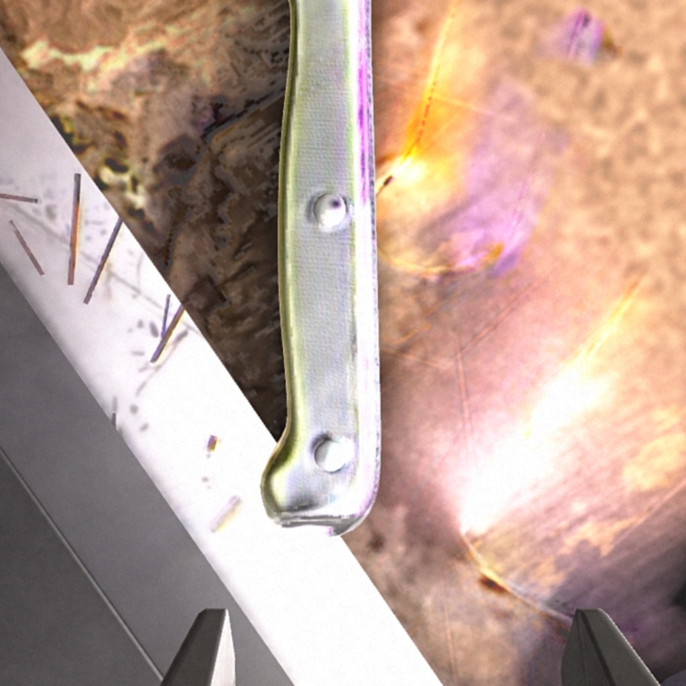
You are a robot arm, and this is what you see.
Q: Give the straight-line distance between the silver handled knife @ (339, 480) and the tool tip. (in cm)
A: 5.6 cm
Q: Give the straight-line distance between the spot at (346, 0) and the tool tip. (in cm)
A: 10.8 cm
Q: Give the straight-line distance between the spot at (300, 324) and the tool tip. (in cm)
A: 6.7 cm
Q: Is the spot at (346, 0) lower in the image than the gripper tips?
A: no
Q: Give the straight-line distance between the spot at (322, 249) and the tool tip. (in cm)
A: 7.4 cm
